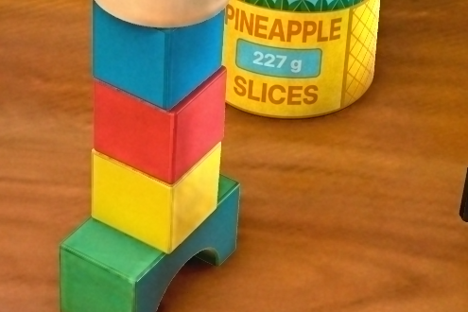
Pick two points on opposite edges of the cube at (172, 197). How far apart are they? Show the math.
True size ≈ 4.1 cm
Edges: (91, 197), (217, 197)
Size in pixels = 217 - 91 = 126 px
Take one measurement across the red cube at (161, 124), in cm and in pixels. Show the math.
True size ≈ 4.1 cm
Edges: (93, 124), (223, 124)
Size in pixels = 223 - 93 = 130 px
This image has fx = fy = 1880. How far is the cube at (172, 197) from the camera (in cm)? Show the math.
Depth = focal length × true size / size in pixels = 1880 × 4.1 / 126 = 61.2 cm
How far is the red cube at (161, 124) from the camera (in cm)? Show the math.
Depth = focal length × true size / size in pixels = 1880 × 4.1 / 130 = 59.3 cm
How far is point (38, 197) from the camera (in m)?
0.663
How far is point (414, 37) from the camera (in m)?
0.742
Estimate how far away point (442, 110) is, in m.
0.707
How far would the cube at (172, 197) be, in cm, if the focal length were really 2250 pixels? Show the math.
Depth = focal length × true size / size in pixels = 2250 × 4.1 / 126 = 73.2 cm
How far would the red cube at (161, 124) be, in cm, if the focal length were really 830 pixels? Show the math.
Depth = focal length × true size / size in pixels = 830 × 4.1 / 130 = 26.2 cm
